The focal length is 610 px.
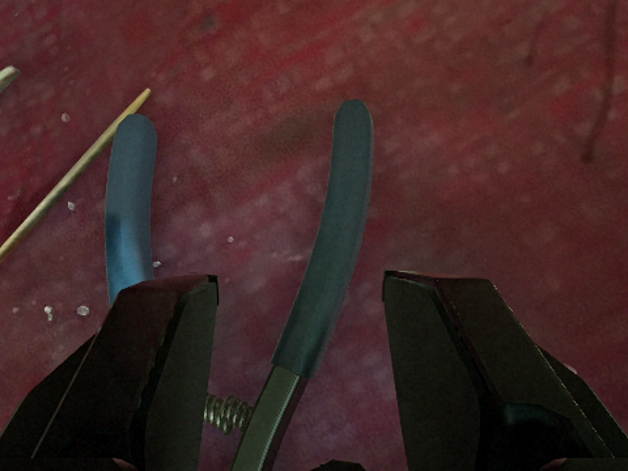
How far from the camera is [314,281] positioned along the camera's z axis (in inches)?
6.74

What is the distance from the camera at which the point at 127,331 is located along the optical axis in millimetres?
65

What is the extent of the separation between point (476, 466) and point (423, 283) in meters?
0.029

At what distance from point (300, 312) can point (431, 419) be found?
99 millimetres

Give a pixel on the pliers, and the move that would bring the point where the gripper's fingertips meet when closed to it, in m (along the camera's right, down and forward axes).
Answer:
(322, 270), offset (0.004, 0.001, 0.065)

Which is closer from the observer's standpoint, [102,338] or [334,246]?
[102,338]

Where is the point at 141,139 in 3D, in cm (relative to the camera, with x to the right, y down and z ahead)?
(-5.7, -3.2, 20.2)

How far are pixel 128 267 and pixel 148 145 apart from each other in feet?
0.144

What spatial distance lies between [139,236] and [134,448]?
147mm

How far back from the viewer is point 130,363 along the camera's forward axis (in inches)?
2.34

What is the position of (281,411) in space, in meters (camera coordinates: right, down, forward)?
(-0.009, 0.048, 0.165)

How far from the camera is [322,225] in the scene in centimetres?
17.6

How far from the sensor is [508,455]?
2.15 inches

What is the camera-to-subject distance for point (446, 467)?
0.065 m

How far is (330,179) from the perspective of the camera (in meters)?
0.180

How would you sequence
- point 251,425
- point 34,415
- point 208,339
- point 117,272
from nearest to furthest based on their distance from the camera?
point 34,415 < point 208,339 < point 251,425 < point 117,272

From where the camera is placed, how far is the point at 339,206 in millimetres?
176

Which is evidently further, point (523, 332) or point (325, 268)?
point (325, 268)
